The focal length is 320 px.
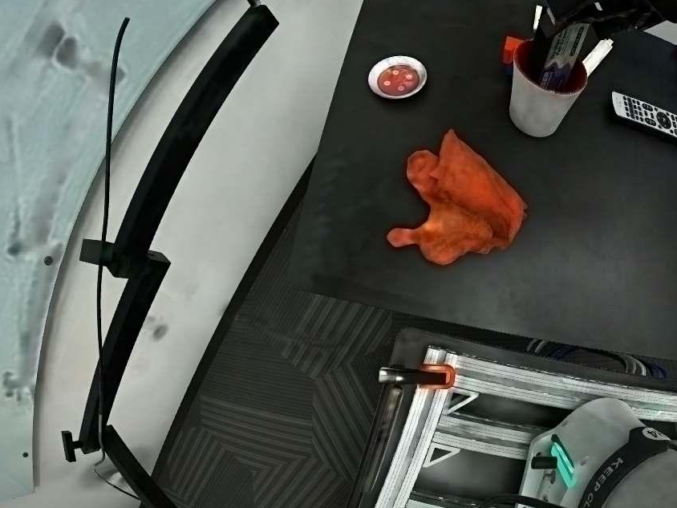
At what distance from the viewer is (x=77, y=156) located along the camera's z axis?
0.482m

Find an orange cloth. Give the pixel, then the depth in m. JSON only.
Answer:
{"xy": [489, 208], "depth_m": 0.342}

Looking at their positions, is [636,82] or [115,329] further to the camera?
[636,82]

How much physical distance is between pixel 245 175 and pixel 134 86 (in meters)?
0.523

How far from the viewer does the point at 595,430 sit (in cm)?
21.9

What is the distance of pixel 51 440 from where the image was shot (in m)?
0.658

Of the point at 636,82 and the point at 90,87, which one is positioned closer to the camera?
the point at 636,82

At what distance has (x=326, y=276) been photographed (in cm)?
41.7

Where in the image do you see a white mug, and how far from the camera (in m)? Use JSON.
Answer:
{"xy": [537, 119], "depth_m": 0.316}

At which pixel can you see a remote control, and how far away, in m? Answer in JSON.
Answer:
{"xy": [661, 123], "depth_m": 0.272}

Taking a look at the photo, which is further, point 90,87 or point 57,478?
point 57,478

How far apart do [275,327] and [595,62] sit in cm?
136.4

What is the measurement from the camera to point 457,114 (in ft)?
1.309

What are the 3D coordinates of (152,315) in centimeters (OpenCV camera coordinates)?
(-62.3, 20.1, 93.8)

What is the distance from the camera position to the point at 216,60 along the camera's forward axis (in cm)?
21.5

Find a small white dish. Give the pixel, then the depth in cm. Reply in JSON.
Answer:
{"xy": [387, 71], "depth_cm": 44.1}

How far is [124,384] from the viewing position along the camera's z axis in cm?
93.0

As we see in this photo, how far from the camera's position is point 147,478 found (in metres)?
0.279

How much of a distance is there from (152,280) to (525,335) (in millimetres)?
405

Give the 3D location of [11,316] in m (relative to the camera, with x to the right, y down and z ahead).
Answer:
(-0.748, 0.131, 0.451)

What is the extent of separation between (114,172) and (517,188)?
79.7 cm
